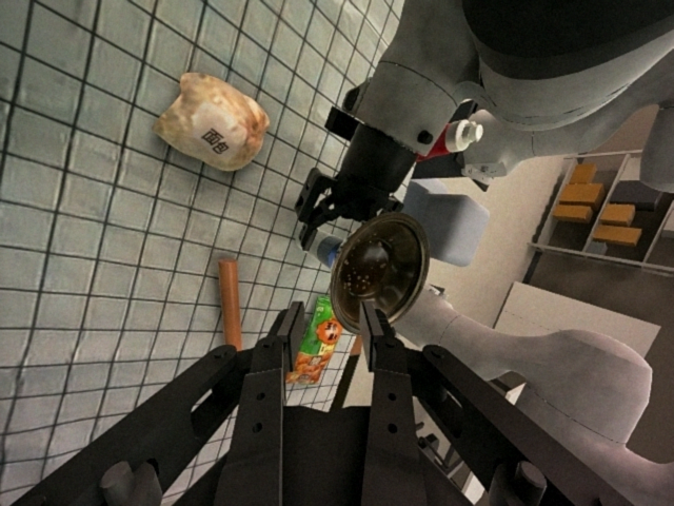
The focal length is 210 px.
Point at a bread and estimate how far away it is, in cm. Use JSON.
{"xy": [207, 123], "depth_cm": 24.2}
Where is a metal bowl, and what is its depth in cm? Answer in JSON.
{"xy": [377, 251], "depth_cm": 24.4}
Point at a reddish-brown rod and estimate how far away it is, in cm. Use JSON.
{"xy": [233, 311], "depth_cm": 32.5}
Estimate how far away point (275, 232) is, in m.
0.350
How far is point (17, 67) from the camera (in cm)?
19.2
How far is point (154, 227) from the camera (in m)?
0.271
